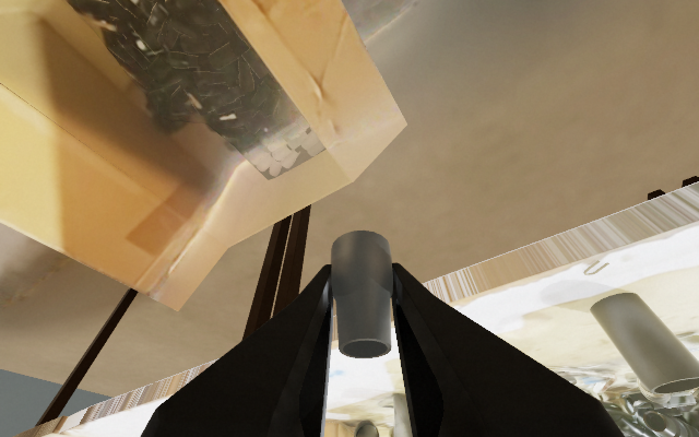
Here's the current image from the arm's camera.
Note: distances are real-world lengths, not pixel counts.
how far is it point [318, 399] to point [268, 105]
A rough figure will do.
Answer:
Best guess: 20 inches.
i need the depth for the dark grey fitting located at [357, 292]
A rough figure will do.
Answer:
Estimated at 4 inches.
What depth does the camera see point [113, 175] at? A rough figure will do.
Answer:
Looks like 16 inches.
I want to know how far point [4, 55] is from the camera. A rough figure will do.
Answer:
It's roughly 13 inches from the lens.
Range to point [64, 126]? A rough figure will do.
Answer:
Depth: 14 inches.
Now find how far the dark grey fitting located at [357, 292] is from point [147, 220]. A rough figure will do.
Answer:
About 18 inches, straight-line.
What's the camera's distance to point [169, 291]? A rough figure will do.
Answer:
About 17 inches.
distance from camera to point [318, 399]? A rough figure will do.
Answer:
Around 3 inches.
